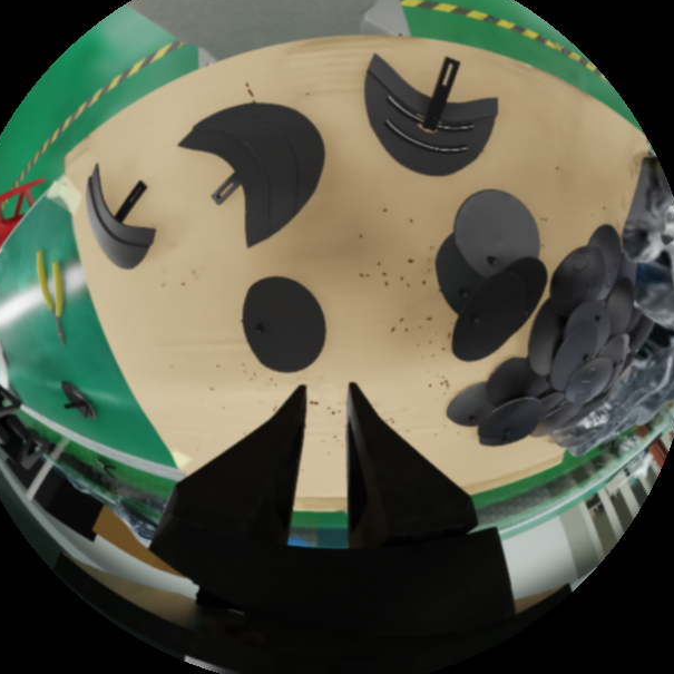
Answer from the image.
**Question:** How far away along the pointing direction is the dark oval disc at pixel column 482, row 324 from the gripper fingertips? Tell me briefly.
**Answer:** 5.1cm from the fingertips.

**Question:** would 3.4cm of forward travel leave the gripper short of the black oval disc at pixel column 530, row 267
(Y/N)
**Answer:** Y

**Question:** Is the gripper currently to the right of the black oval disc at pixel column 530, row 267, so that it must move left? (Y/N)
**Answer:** N

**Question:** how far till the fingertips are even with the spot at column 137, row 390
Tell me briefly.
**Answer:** 6.1cm forward.

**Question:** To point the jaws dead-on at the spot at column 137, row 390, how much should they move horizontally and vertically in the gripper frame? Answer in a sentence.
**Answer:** You'd move 20.4cm to the left and 8.6cm down.

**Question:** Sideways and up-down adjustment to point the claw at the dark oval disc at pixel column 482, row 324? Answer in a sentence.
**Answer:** I'd say 10.3cm to the right and 1.0cm up.

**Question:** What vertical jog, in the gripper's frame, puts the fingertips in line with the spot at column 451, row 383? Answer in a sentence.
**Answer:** It's 4.8cm down in the gripper's frame.

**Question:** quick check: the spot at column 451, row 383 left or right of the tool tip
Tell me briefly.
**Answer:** Right, that's it.

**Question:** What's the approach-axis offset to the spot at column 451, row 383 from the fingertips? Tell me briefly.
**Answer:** Around 5.8cm forward.

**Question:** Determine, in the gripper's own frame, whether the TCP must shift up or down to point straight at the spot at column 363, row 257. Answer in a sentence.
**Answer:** Shift up.

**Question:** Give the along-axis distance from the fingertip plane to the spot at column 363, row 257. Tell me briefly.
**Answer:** 5.8cm in the pointing direction.

